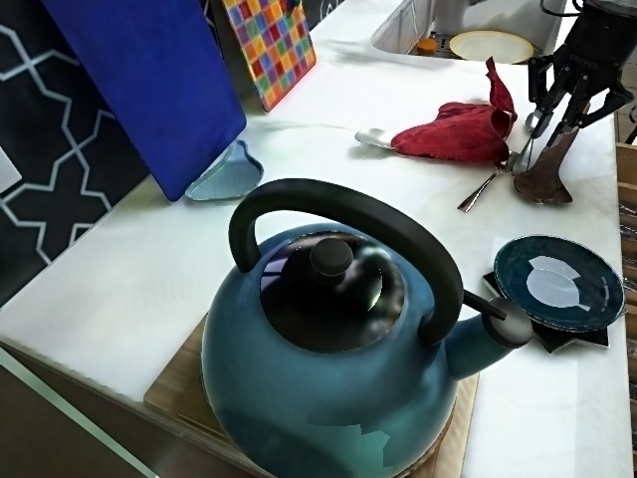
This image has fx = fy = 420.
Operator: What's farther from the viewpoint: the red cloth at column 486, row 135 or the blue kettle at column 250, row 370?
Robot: the red cloth
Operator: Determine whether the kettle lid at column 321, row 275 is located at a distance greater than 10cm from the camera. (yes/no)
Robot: yes
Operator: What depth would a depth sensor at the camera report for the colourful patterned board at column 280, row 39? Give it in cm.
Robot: 77.5cm
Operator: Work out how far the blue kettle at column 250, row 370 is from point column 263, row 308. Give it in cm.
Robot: 4.1cm
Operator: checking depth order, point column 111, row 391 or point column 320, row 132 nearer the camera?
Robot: point column 111, row 391
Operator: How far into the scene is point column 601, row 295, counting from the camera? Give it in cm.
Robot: 44.4cm
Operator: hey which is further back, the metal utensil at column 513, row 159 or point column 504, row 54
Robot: point column 504, row 54
